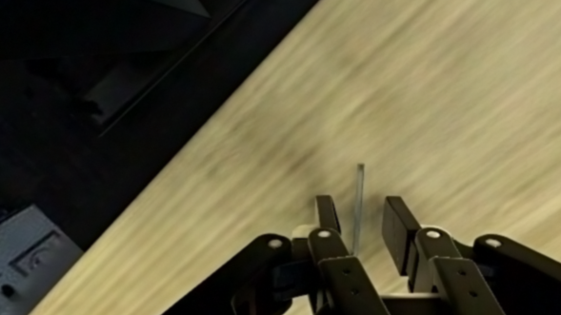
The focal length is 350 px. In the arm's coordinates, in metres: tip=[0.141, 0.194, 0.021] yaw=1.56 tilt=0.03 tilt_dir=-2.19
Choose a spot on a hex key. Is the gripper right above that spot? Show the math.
Hex key: pixel (354, 248)
Spot straight below the gripper: (353, 205)
Offset right in the picture ≈ 0.002 m
Offset up in the picture ≈ -0.024 m
Picture right, in the arm's axes = (cos(yaw), sin(yaw)) = (cos(1.56), sin(1.56)) = (0.011, 1.000)
Picture up, in the arm's axes = (-sin(yaw), cos(yaw)) = (-1.000, 0.011)
Move = offset right · picture right + offset up · picture up = 0.002 · (0.011, 1.000) + (-0.024) · (-1.000, 0.011) = (0.024, 0.002) m
Target = tip + move = (0.141, 0.194) + (0.024, 0.002) = (0.165, 0.196) m
Length of the move = √(0.024² + 0.002²) = 0.024 m
Lined up (within 0.02 m)? 0.024 ≥ 0.02, so no
